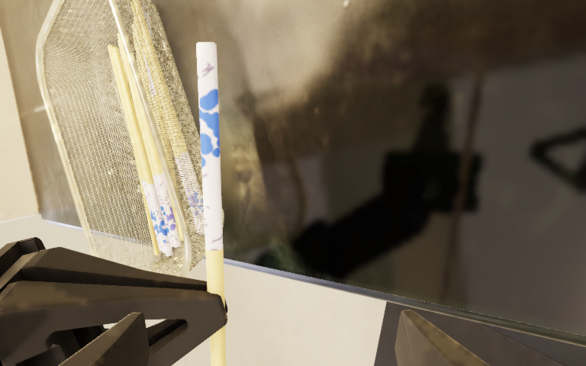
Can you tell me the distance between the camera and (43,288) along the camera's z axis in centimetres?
15.2

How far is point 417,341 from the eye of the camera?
0.09 metres

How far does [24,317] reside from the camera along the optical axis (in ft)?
0.46

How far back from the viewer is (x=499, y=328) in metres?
0.84

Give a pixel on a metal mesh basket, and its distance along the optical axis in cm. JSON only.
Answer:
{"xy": [178, 264], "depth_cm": 39.3}

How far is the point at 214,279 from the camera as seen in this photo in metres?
0.17

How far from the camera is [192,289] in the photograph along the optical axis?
17.3 centimetres

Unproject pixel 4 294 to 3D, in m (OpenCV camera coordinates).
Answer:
(-0.102, 0.039, 0.145)

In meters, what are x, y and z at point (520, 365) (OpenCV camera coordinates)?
(0.449, 0.360, 0.811)

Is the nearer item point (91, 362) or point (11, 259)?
point (91, 362)

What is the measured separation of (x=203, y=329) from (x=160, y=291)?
24 mm

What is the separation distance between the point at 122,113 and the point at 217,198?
14.70 inches

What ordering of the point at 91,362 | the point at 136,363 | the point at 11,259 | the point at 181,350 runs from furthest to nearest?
the point at 11,259, the point at 181,350, the point at 136,363, the point at 91,362

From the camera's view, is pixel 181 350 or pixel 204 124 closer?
pixel 204 124

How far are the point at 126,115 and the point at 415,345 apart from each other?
41.7 cm

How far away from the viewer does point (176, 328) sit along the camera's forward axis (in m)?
0.18

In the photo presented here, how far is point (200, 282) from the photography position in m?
0.17

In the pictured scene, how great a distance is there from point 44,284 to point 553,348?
92.3 cm
